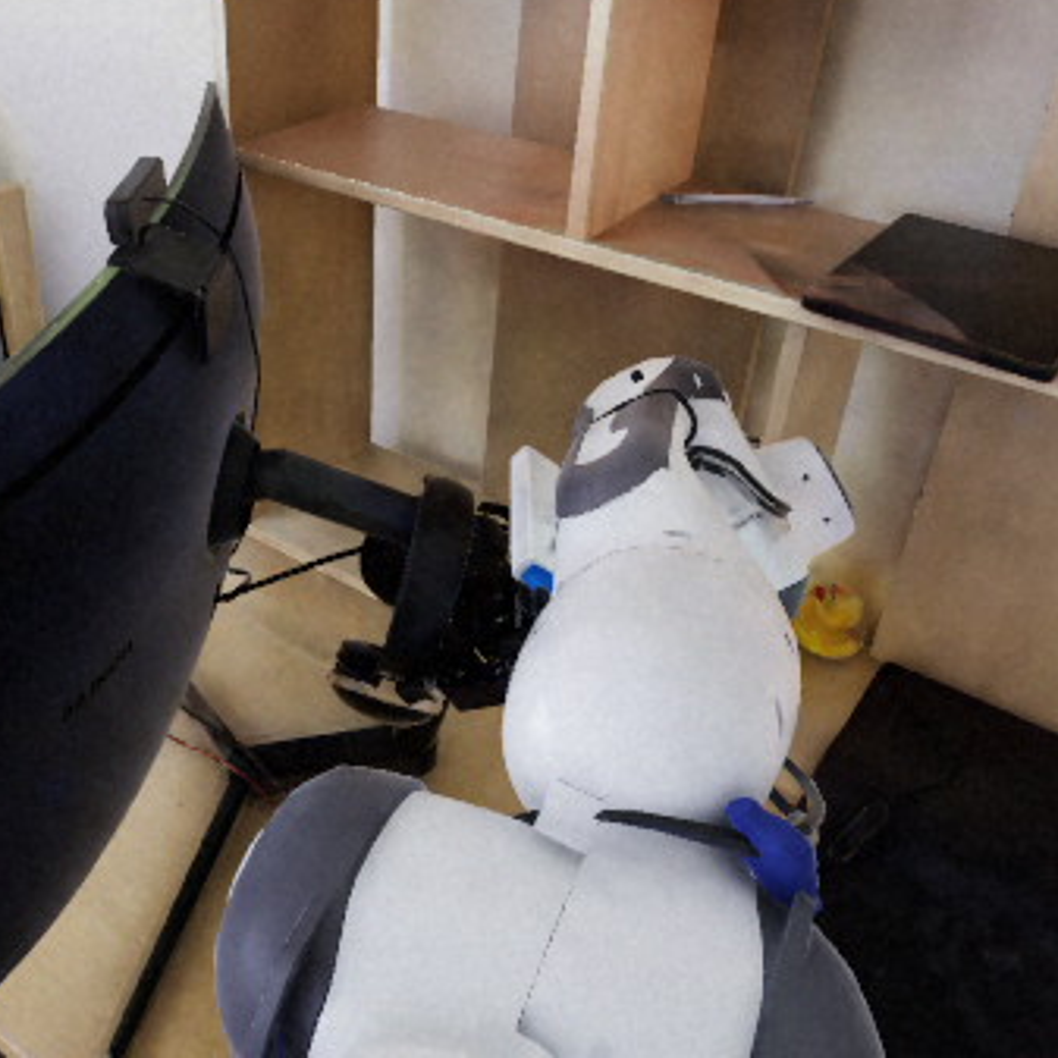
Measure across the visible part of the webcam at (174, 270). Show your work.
Physical size ≈ 12.5 cm
Edge pixels: (116, 187), (222, 338)
Size in pixels = sqrt((222 - 116)^2 + (338 - 187)^2) = 184 px
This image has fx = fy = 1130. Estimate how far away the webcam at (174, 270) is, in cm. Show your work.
Distance = focal length * physical size / size in pixels = 1130 * 12.5 / 184 = 76.8 cm
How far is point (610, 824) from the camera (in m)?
0.371
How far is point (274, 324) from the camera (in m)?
1.301
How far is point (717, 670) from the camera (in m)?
0.379
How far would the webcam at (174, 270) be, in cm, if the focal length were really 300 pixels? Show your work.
Distance = focal length * physical size / size in pixels = 300 * 12.5 / 184 = 20.4 cm
